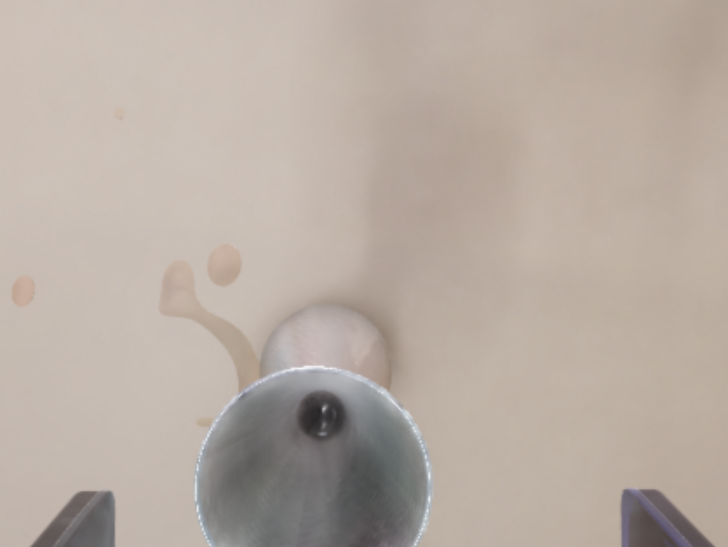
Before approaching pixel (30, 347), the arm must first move 105 millimeters left and 11 millimeters up.
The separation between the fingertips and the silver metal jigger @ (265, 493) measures 51 millimeters.
